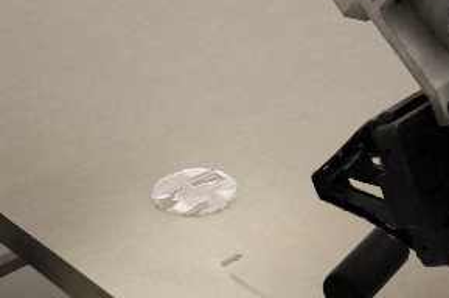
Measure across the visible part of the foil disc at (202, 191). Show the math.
Physical size ≈ 7.9 cm
Edge pixels: (152, 191), (237, 191)
Apparent size = 237 - 152 = 85 px
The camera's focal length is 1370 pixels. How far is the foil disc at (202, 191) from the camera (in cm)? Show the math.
Distance from the camera = focal length × physical size / apparent size = 1370 × 7.9 / 85 = 127.3 cm
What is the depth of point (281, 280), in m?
1.16
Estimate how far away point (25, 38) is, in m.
1.56
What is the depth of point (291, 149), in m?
1.35
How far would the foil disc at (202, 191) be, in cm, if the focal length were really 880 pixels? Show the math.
Distance from the camera = focal length × physical size / apparent size = 880 × 7.9 / 85 = 81.8 cm
